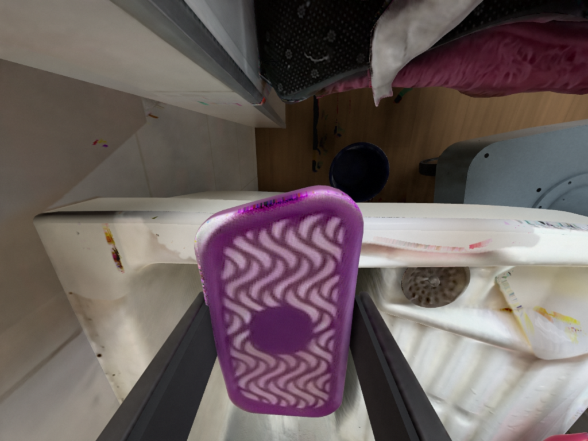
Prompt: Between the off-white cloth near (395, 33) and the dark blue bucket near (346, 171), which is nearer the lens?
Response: off-white cloth

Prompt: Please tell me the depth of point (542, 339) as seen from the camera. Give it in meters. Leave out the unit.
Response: 0.202

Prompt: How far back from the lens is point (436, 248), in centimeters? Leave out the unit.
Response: 15.0

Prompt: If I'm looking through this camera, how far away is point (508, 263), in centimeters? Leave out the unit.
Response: 15.6

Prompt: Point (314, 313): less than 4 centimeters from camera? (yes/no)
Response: no

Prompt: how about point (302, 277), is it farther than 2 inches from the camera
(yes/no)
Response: yes

